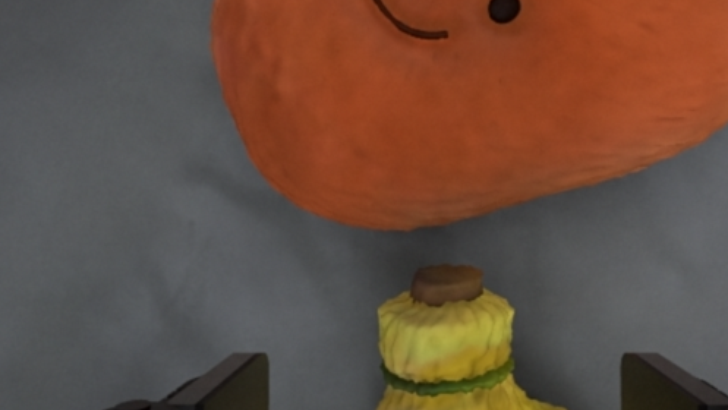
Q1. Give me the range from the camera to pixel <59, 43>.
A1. 26.6 cm

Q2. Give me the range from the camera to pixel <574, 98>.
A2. 16.3 cm

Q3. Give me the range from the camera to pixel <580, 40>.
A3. 15.7 cm

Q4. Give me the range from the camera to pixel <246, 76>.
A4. 18.4 cm

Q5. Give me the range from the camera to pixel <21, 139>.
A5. 27.1 cm

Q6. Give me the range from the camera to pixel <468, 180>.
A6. 17.6 cm

